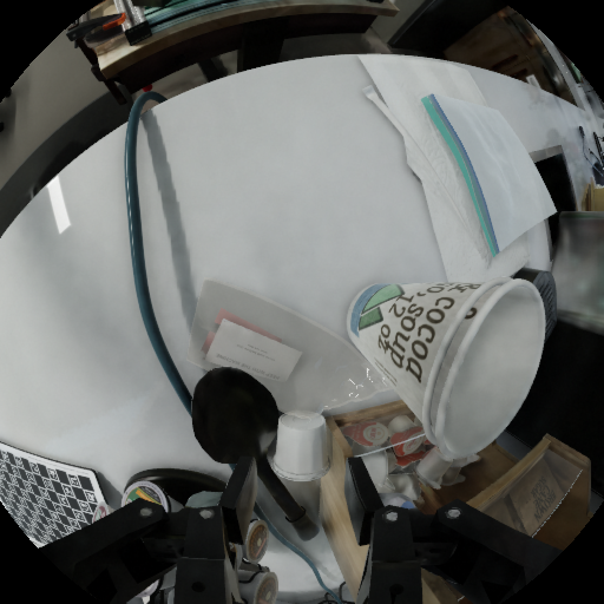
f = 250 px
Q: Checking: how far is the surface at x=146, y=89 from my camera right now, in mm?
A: 303 millimeters.
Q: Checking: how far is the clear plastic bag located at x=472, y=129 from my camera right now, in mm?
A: 168 millimeters.
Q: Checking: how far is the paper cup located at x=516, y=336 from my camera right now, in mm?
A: 107 millimeters.
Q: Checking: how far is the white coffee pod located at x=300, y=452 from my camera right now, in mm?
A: 161 millimeters.
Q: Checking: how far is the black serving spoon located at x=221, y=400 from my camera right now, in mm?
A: 172 millimeters.
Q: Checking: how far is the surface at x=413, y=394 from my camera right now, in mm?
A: 97 millimeters.
